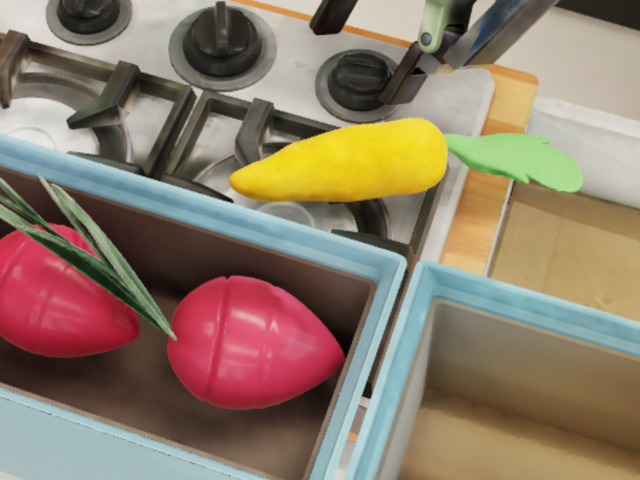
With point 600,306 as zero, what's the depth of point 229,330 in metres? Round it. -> -0.30 m
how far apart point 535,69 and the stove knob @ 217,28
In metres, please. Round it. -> 0.83 m
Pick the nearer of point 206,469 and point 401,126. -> point 206,469
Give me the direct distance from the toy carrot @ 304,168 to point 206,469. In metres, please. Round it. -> 0.21 m
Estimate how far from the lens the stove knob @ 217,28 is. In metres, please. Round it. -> 0.69 m
